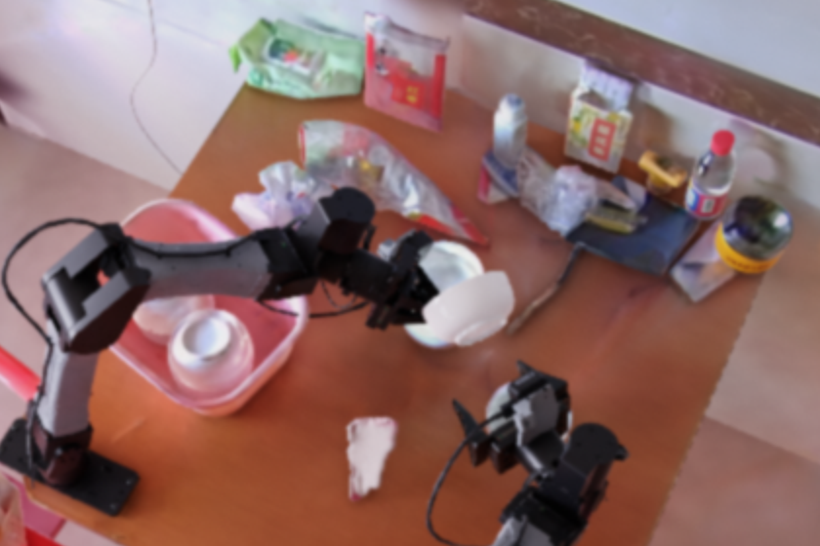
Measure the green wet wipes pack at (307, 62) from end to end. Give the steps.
Actual size ~ 21.1 cm
Edges: (232, 44), (363, 76)
Size in the image = sqrt((363 - 232)**2 + (76 - 44)**2) = 135 px
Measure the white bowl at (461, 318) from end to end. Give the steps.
Actual size ~ 10.9 cm
Edges: (431, 330), (511, 290)
Size in the image = sqrt((511 - 431)**2 + (330 - 290)**2) = 89 px
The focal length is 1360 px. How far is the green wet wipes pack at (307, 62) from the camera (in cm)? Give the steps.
Depth = focal length * actual size / size in the image = 1360 * 21.1 / 135 = 212.6 cm
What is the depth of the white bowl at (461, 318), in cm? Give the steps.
Depth = focal length * actual size / size in the image = 1360 * 10.9 / 89 = 166.6 cm
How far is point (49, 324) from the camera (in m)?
1.575
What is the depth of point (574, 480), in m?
1.495
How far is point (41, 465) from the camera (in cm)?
178.8
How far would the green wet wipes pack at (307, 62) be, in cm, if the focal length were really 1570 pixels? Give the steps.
Depth = focal length * actual size / size in the image = 1570 * 21.1 / 135 = 245.4 cm
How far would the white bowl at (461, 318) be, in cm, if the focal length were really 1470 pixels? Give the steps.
Depth = focal length * actual size / size in the image = 1470 * 10.9 / 89 = 180.0 cm
